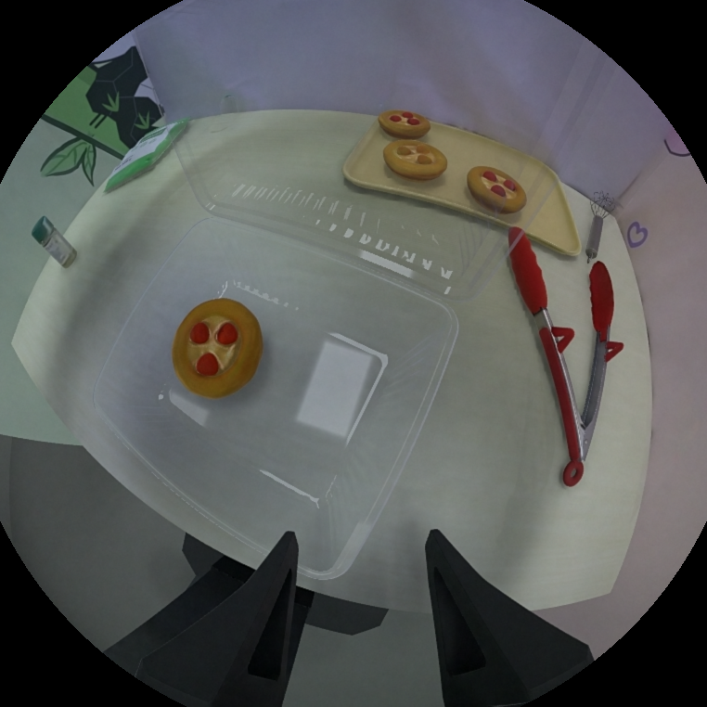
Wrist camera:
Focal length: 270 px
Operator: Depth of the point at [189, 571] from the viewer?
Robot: 695 mm
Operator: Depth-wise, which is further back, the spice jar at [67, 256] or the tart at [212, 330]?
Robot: the spice jar
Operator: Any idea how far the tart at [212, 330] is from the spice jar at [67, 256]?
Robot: 361 mm
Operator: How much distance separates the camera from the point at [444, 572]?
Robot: 65 mm
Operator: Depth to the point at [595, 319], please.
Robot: 206 mm
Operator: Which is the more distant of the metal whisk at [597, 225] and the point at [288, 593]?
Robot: the metal whisk at [597, 225]
